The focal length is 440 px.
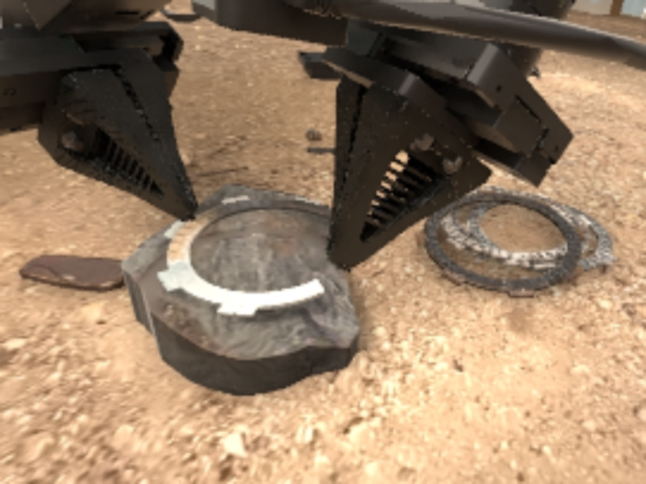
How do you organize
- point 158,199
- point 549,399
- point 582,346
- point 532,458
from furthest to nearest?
point 158,199, point 582,346, point 549,399, point 532,458

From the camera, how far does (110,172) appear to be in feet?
0.893

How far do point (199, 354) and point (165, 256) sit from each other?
62mm

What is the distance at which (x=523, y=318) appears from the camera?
0.777ft

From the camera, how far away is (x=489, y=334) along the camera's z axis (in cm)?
22.9

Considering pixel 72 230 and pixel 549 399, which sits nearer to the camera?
pixel 549 399

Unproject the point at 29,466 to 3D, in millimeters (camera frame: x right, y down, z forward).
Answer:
(-99, 80, 190)

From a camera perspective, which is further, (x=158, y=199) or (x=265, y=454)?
(x=158, y=199)

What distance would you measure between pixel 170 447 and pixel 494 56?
0.610 feet

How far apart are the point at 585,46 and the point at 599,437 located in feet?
0.561

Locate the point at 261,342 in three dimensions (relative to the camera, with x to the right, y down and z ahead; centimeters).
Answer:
(-2.3, 4.3, 20.3)

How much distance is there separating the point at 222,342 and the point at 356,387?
0.061m

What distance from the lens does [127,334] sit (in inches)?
9.53

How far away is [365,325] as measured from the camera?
0.241 meters

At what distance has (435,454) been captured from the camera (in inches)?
7.00

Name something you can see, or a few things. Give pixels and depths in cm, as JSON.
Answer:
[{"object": "brown broken fragment", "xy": [106, 277], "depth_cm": 27.5}, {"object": "mottled clutch plate", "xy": [556, 253], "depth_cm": 27.3}, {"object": "broken clutch plate", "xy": [177, 272], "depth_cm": 23.0}]

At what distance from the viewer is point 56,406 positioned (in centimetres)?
21.1

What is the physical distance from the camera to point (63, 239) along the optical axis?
318 mm
